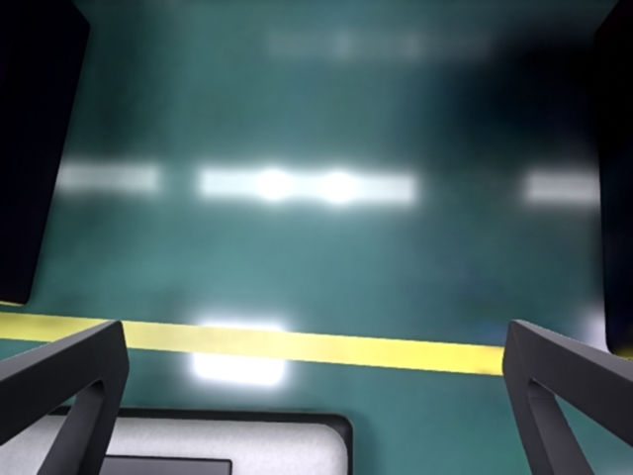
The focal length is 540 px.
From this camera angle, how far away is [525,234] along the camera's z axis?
0.87 meters

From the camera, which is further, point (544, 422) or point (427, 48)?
point (427, 48)

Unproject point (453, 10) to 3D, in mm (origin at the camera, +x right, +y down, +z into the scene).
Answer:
(247, -410, 970)

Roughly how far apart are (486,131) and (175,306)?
1.975 feet

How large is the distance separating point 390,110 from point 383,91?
0.124 ft

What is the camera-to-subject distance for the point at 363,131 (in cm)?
93.4

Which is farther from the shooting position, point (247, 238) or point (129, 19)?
point (129, 19)

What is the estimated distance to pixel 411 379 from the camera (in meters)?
0.84

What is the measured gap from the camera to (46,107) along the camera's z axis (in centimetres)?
90.5

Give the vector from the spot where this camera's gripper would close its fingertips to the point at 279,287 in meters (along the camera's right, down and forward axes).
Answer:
(-0.061, 0.058, 0.761)

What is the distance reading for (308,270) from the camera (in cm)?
89.0

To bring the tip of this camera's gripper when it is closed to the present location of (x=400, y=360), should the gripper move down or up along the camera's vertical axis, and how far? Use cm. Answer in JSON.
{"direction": "down", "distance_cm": 16.9}

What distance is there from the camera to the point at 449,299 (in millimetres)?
862

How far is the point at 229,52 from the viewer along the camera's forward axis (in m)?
0.99

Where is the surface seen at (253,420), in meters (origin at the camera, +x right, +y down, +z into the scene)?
(-0.087, 0.254, 0.747)

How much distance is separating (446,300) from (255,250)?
323mm

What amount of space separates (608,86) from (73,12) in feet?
3.02

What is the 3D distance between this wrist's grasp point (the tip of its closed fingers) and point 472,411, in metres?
0.78

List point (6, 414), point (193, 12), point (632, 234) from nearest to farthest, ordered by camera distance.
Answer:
point (6, 414) → point (632, 234) → point (193, 12)

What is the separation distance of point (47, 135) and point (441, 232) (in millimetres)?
684

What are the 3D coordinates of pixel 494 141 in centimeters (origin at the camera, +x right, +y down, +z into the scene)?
(30.1, -16.4, 91.2)

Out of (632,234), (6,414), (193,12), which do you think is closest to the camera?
(6,414)

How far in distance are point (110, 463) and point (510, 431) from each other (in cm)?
56.8

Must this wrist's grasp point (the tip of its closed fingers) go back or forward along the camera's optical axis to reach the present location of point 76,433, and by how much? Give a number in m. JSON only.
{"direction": "back", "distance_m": 0.019}

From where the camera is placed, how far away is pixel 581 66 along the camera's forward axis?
0.93 m

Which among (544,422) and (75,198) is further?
(75,198)

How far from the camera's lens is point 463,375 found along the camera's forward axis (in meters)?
0.83
